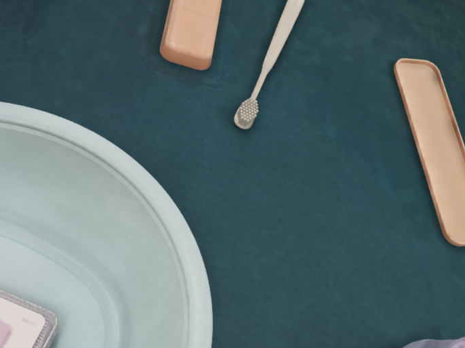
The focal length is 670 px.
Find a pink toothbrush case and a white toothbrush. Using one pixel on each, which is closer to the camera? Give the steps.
Pink toothbrush case: at (188, 41), depth ≈ 56.2 cm
White toothbrush: at (286, 21), depth ≈ 62.3 cm
Comparison: 56.2 < 62.3
Closer: pink toothbrush case
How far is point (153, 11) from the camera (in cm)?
58.5
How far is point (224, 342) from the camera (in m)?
0.475
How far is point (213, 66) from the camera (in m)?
0.581
